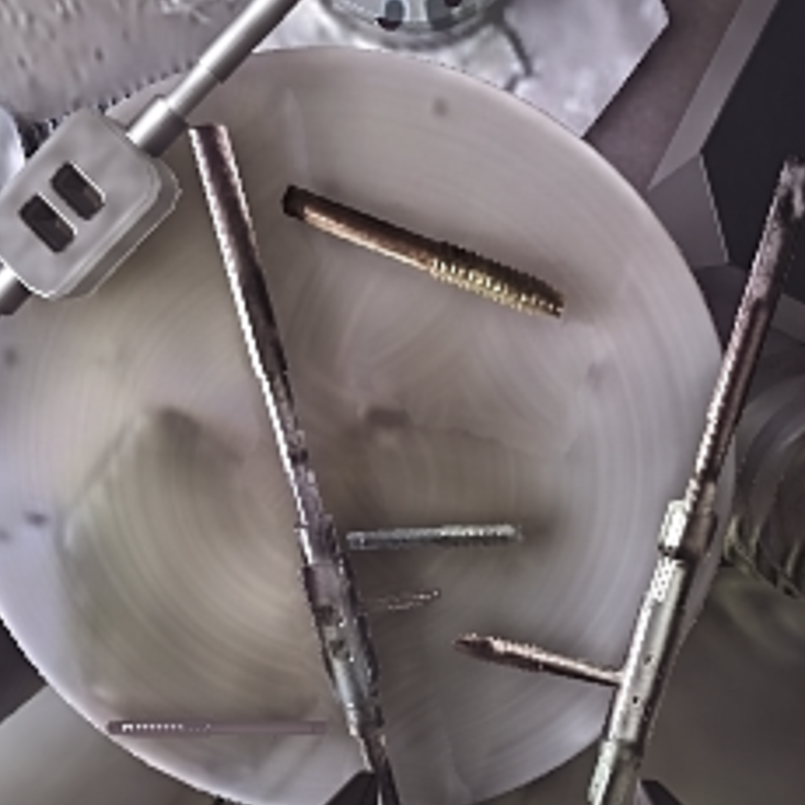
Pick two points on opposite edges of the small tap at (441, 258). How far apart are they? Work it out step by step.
Actual span ~ 7.7 cm
Endpoints: (283, 196), (563, 307)
Apparent span = sqrt((563 - 283)**2 + (307 - 196)**2) = 301 px
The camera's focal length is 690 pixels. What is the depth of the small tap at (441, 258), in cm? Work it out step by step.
Distance from the camera = focal length * actual span / apparent span = 690 * 7.7 / 301 = 17.7 cm
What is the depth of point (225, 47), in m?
0.17
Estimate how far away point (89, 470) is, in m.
0.20
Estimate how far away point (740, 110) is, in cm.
52.5
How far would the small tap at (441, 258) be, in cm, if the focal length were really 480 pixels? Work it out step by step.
Distance from the camera = focal length * actual span / apparent span = 480 * 7.7 / 301 = 12.3 cm
